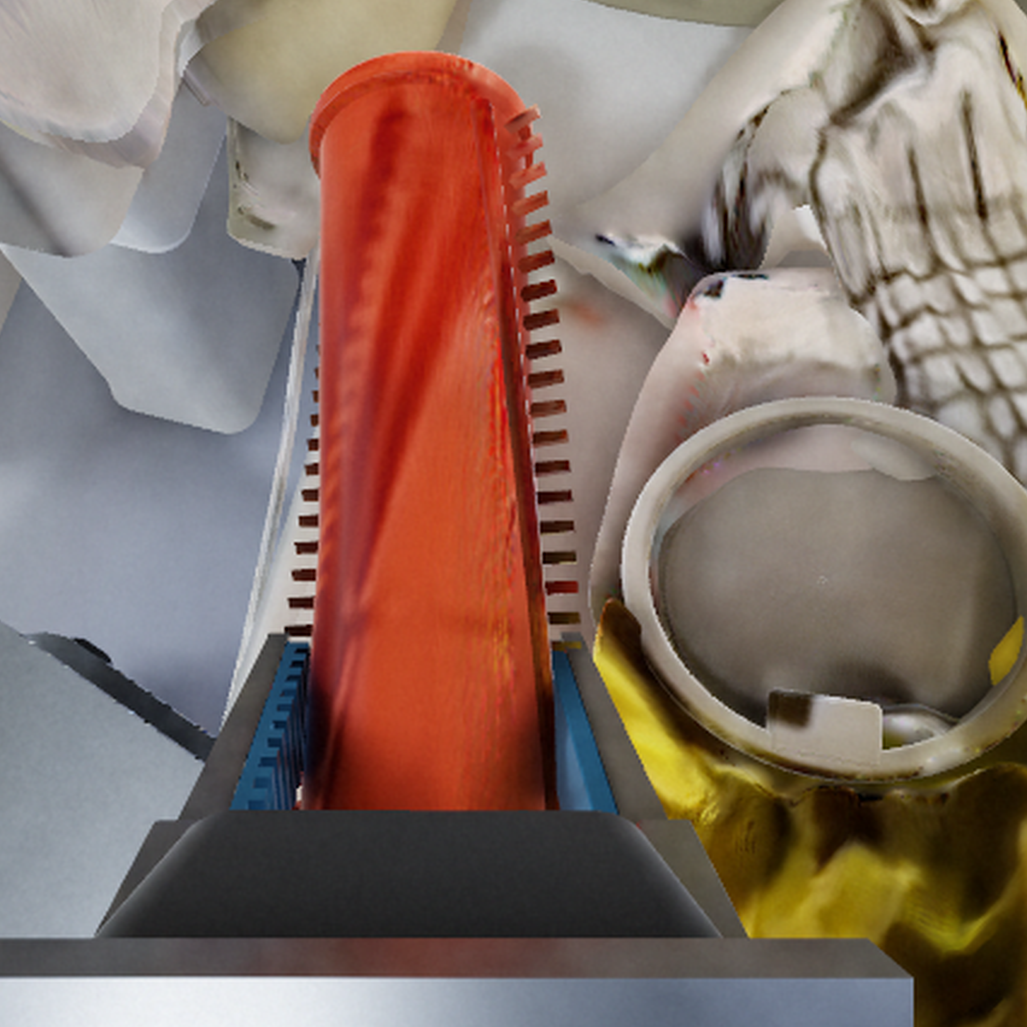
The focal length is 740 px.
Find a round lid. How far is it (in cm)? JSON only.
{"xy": [885, 589], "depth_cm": 17.9}
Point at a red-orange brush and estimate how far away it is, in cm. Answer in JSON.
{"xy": [408, 172], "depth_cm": 12.0}
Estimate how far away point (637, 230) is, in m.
0.209
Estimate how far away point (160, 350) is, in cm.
87.1
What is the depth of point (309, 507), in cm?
21.0
